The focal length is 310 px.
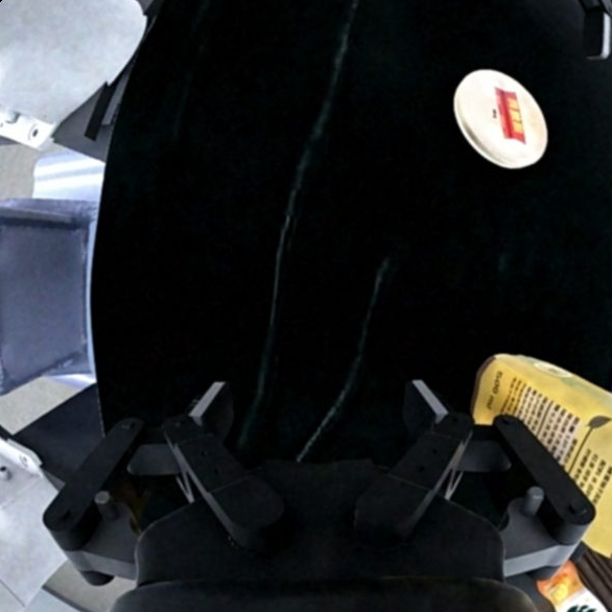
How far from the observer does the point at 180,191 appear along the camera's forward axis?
0.183 meters

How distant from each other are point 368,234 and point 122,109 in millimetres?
212

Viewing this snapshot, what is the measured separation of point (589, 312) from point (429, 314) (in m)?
0.166

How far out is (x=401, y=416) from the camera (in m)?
0.202

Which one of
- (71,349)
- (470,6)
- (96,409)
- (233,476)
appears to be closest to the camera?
(233,476)

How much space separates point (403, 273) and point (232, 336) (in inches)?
4.66

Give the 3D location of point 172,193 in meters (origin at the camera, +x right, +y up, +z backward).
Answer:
(-0.090, 0.076, -0.183)

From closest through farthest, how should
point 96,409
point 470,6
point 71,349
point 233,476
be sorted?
point 233,476 < point 470,6 < point 71,349 < point 96,409

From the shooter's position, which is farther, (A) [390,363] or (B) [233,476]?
(A) [390,363]

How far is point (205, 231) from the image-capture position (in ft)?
0.612

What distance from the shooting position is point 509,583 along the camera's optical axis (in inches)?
9.63

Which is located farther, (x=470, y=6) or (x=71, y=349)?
(x=71, y=349)

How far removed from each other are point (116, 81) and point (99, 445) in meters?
0.261

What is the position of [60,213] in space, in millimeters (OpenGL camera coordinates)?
(-318, 121, -293)

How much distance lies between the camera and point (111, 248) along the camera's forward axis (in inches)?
7.47

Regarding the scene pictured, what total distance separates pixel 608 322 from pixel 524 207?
0.151 metres

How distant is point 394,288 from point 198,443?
0.150 meters

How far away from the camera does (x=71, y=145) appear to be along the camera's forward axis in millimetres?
244

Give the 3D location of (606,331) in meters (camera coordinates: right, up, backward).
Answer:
(0.282, -0.022, -0.187)

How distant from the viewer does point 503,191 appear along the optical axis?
0.576 ft

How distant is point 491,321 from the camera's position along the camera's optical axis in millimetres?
190

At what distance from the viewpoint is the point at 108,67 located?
0.487 ft
